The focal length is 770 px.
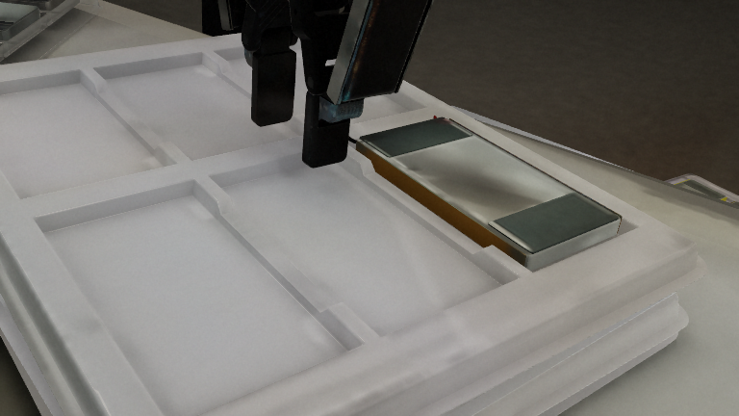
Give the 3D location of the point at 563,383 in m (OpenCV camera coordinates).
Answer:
(0.077, 0.070, 0.306)

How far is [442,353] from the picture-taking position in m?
0.258

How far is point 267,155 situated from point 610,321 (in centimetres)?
17.4

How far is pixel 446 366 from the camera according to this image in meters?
0.253

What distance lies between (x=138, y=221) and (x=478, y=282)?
0.145 m

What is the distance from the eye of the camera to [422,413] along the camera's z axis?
0.812 feet

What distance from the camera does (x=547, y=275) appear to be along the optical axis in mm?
303

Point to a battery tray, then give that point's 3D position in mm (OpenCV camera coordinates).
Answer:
(706, 183), at (519, -38, 1186)

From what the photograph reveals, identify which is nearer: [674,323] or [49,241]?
[49,241]

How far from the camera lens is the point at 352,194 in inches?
14.23

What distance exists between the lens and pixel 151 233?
31.8 cm

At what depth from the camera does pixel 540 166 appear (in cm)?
38.7

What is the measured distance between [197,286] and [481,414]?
0.378ft

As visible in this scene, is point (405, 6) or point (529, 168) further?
point (529, 168)

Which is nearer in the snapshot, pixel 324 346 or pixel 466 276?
pixel 324 346

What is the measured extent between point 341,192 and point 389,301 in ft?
0.276

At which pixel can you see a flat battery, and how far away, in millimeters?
(465, 197), 346 millimeters

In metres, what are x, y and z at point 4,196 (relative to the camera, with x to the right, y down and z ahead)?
(-0.150, -0.005, 0.317)

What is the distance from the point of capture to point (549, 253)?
31.9cm
